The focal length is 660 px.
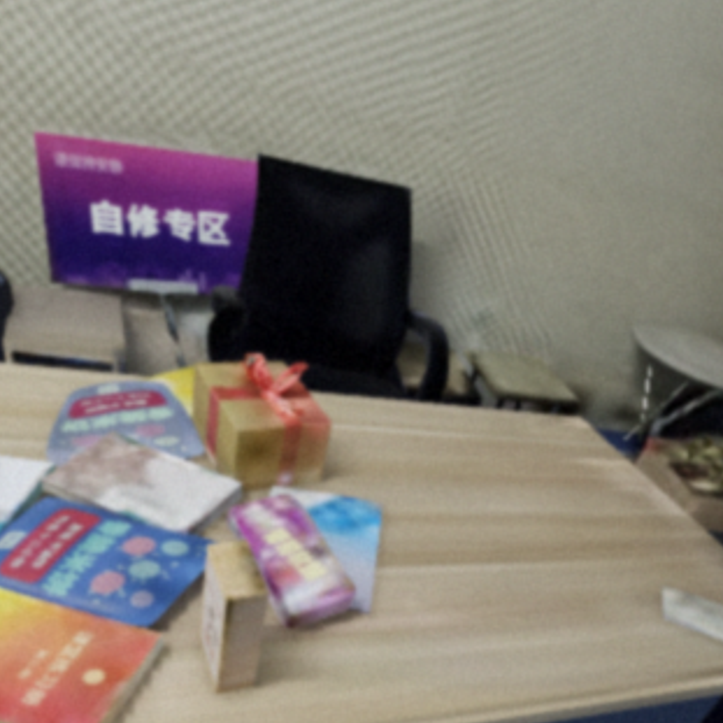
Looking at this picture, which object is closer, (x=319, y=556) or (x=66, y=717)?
(x=66, y=717)

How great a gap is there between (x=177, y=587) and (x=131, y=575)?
0.056m

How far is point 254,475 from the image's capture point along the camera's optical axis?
3.563 ft

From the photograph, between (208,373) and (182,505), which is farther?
(208,373)

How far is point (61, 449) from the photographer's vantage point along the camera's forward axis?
106.9cm

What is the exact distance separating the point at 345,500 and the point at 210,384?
0.282 m

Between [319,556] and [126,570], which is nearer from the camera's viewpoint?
[126,570]

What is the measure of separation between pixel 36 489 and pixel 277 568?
356 millimetres

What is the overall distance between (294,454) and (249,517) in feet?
0.545

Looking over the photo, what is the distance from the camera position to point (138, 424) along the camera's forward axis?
1.173 m

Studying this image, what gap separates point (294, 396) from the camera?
115.7 cm

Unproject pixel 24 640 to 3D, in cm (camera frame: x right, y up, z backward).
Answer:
(-38.3, -31.1, -74.1)

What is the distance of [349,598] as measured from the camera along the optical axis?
0.862 m

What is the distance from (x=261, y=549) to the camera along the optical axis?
35.75 inches

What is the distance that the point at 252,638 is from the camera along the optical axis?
719 millimetres

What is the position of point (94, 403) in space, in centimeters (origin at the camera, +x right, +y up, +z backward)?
(-45.9, -8.6, -118.9)

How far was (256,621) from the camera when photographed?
709 mm
